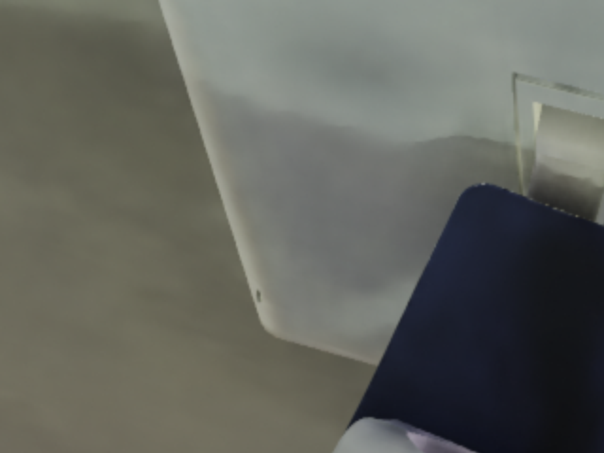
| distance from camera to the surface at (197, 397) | 0.318 m |
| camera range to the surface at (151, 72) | 0.236 m |
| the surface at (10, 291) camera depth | 0.307 m |
